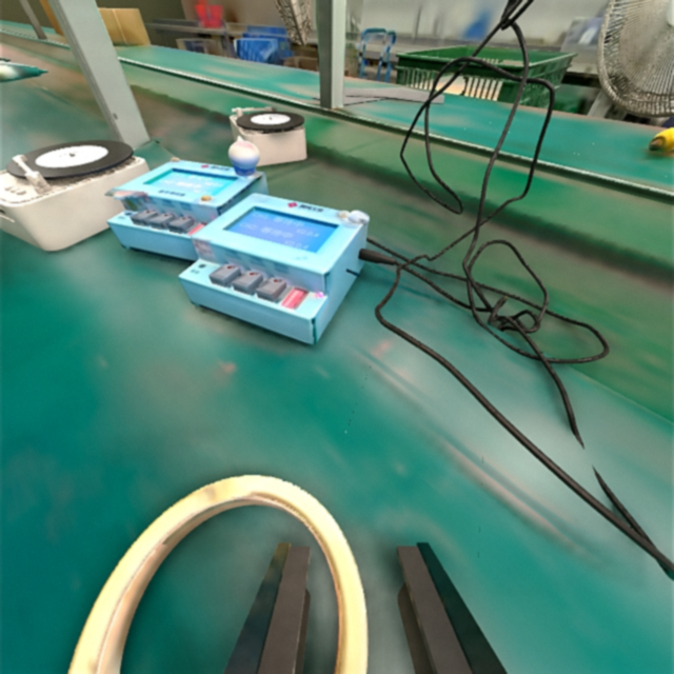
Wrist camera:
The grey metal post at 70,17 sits 32.7 cm from the camera.
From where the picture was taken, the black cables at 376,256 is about 20.8 cm away.
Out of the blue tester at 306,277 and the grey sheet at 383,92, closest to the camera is the blue tester.
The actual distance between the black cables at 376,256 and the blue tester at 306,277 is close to 6.5 cm.
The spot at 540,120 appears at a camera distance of 61.3 cm.
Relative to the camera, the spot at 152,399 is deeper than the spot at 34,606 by 5.6 cm.
